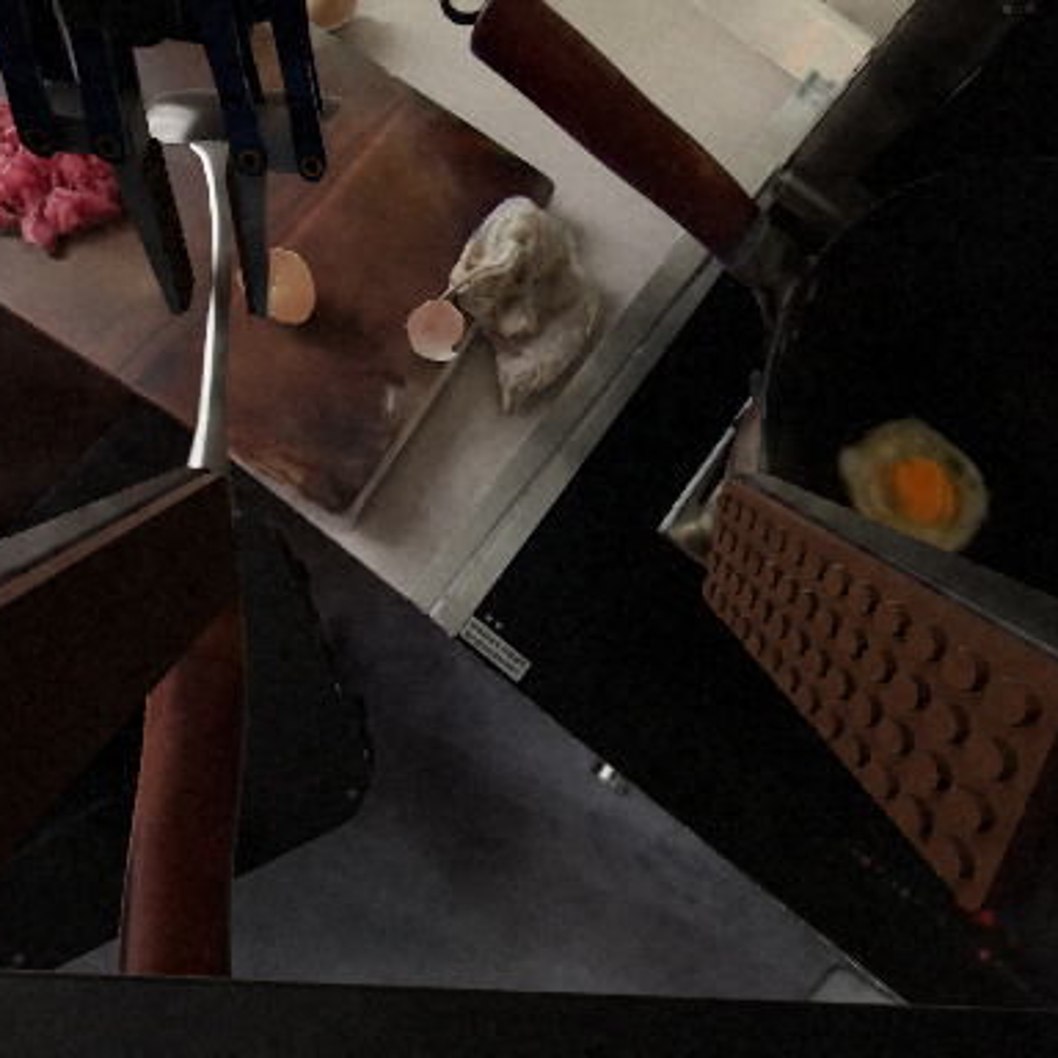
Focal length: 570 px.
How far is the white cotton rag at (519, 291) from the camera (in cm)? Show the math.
Actual size ≈ 12.4 cm
Opposite edges: (481, 223), (564, 369)
Size in the image = √((564 − 481)² + (369 − 223)²) = 168 px
Depth = focal length × actual size / size in the image = 570 × 12.4 / 168 = 42.1 cm
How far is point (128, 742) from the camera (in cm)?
66.4
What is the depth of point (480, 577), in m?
0.426
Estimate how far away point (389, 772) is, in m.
1.141
